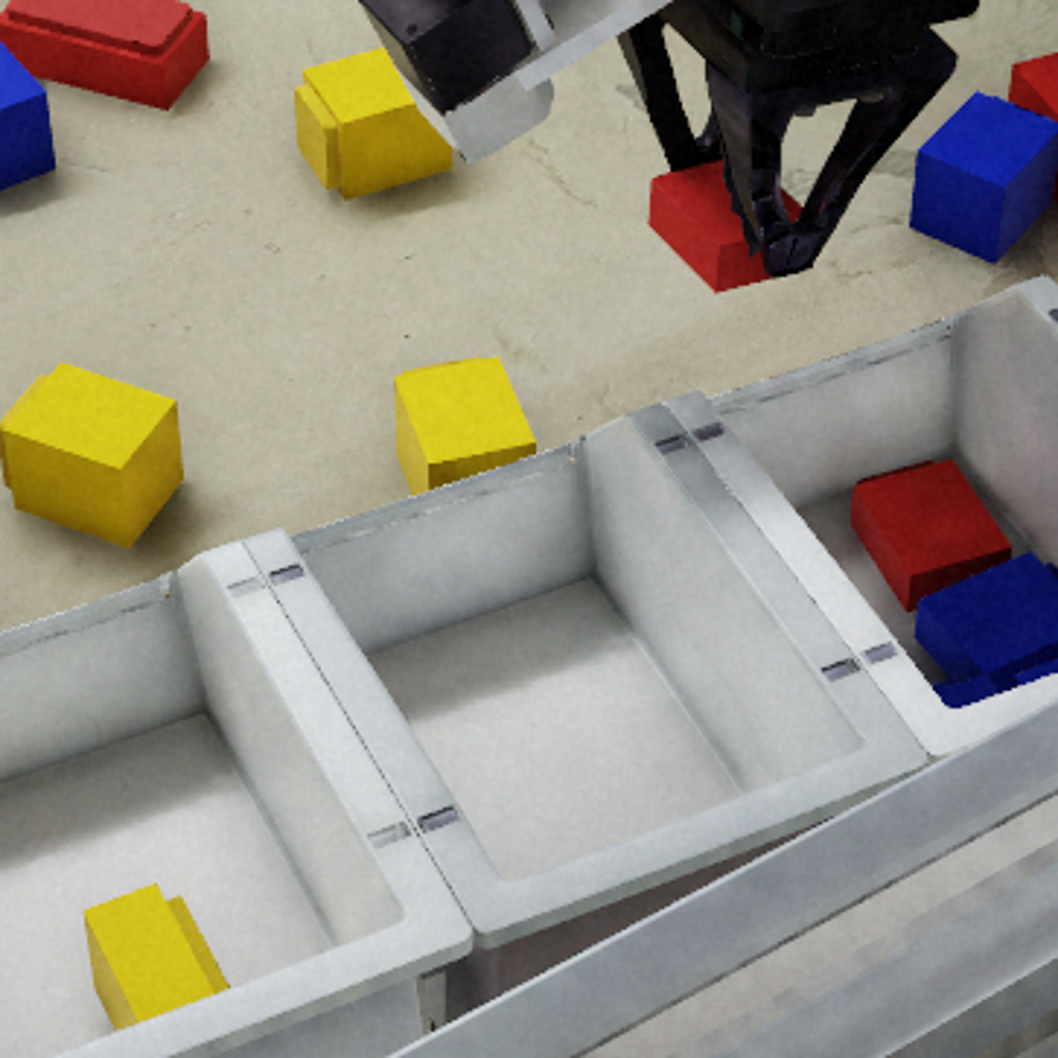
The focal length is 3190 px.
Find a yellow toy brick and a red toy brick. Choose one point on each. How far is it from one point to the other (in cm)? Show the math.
Yellow toy brick: at (91, 429), depth ≈ 91.0 cm
Red toy brick: at (700, 231), depth ≈ 88.1 cm
Offset in the image plane ≈ 18.2 cm
Depth offset = 91.0 − 88.1 = 2.9 cm
Distance = √(offset in the image plane² + depth offset²) = √(18.2² + 2.9²) = 18.4 cm
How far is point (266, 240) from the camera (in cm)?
102.3
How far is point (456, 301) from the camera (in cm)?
100.3
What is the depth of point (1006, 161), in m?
1.009
